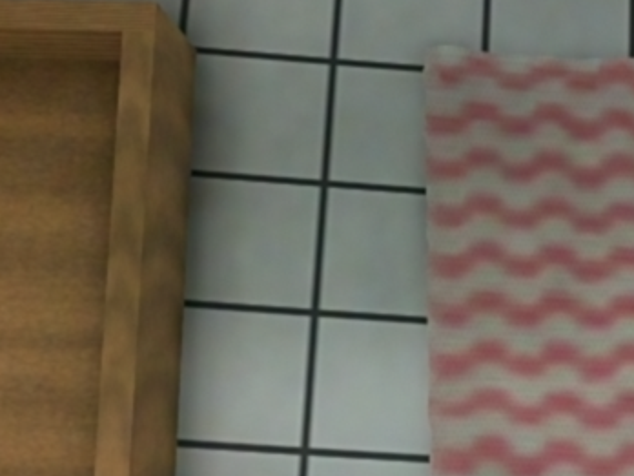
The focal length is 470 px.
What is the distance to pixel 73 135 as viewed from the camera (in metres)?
0.151

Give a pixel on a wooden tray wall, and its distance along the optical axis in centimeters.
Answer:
(128, 433), 12.2 centimeters

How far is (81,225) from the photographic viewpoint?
0.148 metres

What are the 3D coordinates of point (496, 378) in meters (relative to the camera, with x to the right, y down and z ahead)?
(0.055, 0.042, 0.129)

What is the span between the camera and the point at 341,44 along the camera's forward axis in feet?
0.486

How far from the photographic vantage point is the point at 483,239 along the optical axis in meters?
0.133

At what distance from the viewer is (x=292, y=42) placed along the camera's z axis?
15.1 cm

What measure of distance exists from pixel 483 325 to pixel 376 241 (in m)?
0.041

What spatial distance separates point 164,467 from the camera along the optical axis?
13.8cm

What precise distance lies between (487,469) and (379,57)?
0.129 m

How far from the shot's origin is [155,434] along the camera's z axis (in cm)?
13.3

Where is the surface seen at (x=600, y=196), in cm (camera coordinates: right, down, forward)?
(8.8, -1.3, 12.8)

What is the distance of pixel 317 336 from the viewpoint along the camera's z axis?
5.54 inches

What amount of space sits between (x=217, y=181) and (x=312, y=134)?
0.032m

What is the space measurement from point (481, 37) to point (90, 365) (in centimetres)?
15.0
